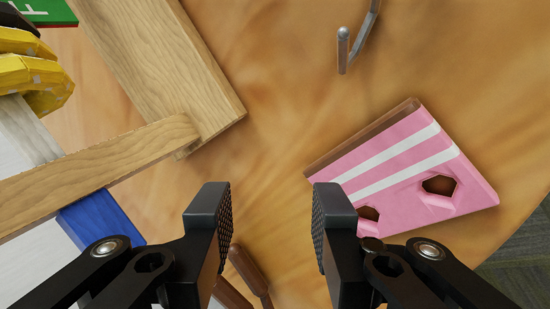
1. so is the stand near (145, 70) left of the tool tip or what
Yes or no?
Yes.
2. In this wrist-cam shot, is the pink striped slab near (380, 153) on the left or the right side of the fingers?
Right.
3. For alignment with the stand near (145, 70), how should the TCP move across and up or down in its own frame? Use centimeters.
9.5 centimeters to the left; 4.0 centimeters up.
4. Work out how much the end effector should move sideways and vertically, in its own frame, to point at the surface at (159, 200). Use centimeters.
14.1 centimeters to the left; 11.1 centimeters down.
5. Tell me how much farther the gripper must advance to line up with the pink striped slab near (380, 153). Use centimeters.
5.1 centimeters.
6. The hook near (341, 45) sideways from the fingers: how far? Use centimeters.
2.4 centimeters to the right.
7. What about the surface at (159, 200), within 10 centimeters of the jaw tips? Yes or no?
No.
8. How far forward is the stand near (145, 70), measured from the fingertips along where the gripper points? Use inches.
5.0 inches.
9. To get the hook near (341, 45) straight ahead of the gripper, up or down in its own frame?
Up.
